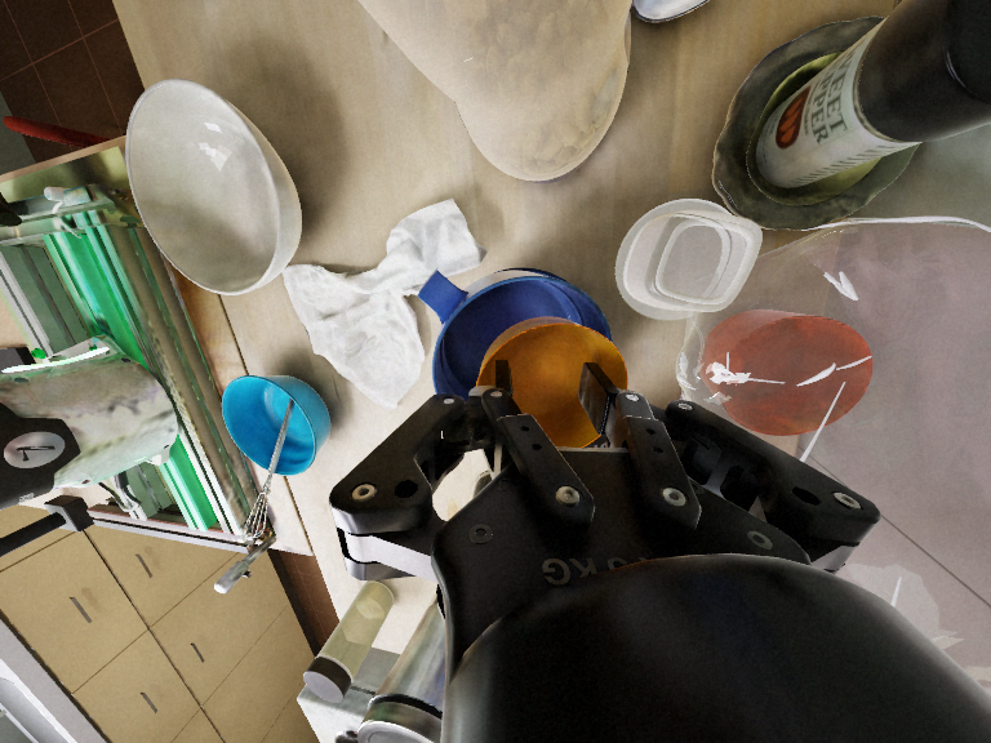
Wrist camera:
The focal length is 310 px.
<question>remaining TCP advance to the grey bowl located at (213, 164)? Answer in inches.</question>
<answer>6.4 inches</answer>
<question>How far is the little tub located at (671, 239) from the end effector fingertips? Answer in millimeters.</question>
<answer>96 millimeters</answer>
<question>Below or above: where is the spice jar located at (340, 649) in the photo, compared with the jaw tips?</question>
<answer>below</answer>
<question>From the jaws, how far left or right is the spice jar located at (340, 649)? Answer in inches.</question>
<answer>left: 7.9 inches</answer>
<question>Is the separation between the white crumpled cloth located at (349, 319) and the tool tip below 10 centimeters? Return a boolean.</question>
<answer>false</answer>
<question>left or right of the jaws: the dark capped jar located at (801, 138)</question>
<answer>right</answer>
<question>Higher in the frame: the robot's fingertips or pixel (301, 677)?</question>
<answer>the robot's fingertips</answer>
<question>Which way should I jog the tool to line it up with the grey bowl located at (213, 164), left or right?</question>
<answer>left</answer>
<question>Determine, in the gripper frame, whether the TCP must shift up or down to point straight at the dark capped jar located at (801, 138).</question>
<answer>up</answer>
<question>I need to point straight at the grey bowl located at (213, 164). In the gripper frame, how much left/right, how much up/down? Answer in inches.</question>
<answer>left: 10.5 inches; up: 4.9 inches</answer>
